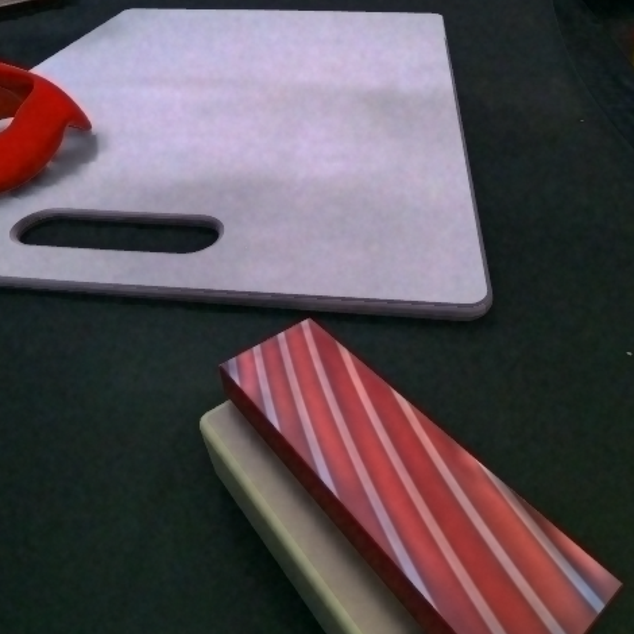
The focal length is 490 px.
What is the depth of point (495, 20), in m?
0.41
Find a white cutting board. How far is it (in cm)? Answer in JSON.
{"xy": [354, 169], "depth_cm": 21.9}
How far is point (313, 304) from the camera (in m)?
0.16
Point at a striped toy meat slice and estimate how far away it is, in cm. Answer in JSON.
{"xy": [439, 561], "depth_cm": 7.4}
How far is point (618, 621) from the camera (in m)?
0.10
